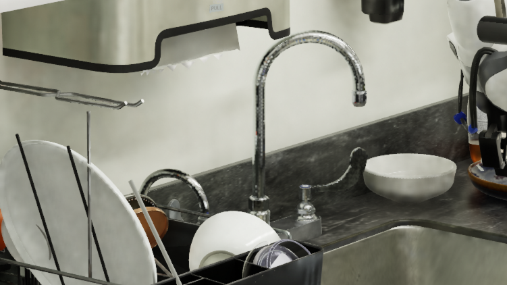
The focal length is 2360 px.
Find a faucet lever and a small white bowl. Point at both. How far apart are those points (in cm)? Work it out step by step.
Faucet lever: pixel (359, 168), depth ≈ 328.6 cm
Small white bowl: pixel (387, 175), depth ≈ 336.8 cm
Offset in the image plane ≈ 4.2 cm
Depth offset = 336.8 - 328.6 = 8.2 cm
Straight-line distance = sqrt(offset in the image plane^2 + depth offset^2) = sqrt(4.2^2 + 8.2^2) = 9.2 cm
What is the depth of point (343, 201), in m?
3.43
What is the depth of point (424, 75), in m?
3.56
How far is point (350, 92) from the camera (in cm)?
341.7
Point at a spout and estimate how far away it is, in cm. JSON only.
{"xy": [275, 46], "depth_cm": 310.8}
